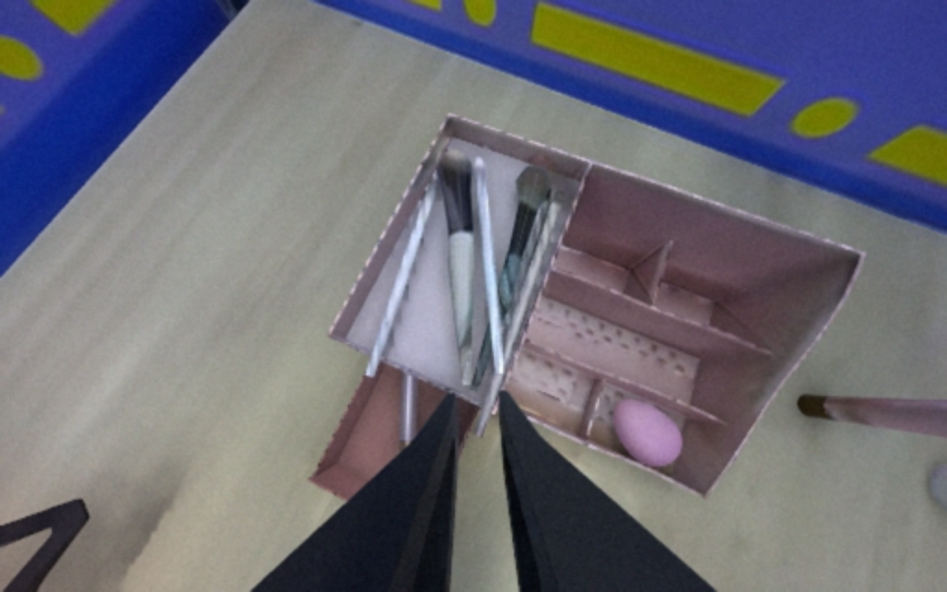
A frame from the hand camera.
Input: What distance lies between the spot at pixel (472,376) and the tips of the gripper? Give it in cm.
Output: 6.8 centimeters.
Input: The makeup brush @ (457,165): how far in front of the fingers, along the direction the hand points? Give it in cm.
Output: 12.1 centimeters.
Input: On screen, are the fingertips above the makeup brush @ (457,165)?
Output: No.
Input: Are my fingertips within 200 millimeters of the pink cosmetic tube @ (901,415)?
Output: No.
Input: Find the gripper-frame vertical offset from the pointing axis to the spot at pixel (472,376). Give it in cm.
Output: 3.4 centimeters down.
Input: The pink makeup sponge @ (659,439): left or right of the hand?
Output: Right.
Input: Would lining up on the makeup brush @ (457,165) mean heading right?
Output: No.
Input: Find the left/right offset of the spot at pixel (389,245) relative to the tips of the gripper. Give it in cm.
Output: 5.5 centimeters to the left.
